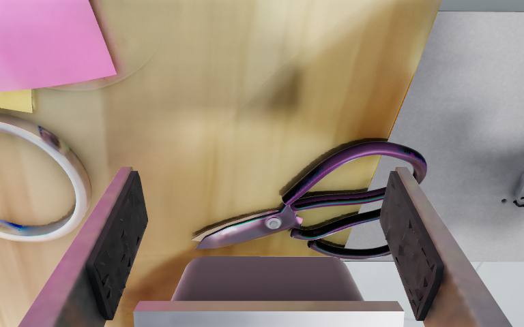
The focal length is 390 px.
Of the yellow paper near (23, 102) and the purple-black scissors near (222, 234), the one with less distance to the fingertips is the purple-black scissors.
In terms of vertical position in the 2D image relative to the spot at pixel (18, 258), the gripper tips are further up.
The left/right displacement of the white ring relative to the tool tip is 12.9 centimeters to the left.
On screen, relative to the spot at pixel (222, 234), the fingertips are higher.
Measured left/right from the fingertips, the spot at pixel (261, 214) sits 0.1 centimeters to the left.
